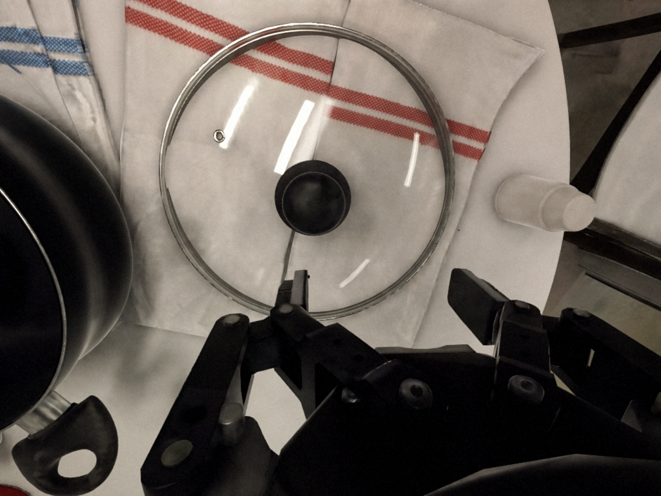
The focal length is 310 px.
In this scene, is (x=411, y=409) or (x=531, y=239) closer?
(x=411, y=409)

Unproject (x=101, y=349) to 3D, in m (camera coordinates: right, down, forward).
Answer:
(-0.233, 0.104, 0.312)

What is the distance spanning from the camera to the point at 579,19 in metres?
0.856

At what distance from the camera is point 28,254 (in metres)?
0.269

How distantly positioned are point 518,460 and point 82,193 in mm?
264

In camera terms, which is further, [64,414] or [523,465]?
[64,414]

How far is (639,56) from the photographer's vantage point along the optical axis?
0.902 meters

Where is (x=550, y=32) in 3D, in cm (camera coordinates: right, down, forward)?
(17.6, -17.2, 24.4)

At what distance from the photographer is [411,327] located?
1.045 feet

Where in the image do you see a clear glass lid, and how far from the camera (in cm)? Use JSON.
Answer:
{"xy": [367, 157], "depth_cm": 23.4}

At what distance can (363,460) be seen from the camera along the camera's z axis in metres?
0.062

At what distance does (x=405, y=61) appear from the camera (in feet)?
0.747

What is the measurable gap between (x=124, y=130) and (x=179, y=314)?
0.541 feet

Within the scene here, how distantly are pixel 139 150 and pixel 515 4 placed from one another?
1.022ft

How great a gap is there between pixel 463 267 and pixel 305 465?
0.287 meters

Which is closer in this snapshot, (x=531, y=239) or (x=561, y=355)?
(x=561, y=355)

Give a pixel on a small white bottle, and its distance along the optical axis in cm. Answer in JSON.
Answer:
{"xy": [543, 207], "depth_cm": 23.5}

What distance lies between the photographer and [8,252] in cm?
26.1

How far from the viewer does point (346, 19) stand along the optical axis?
22.2cm
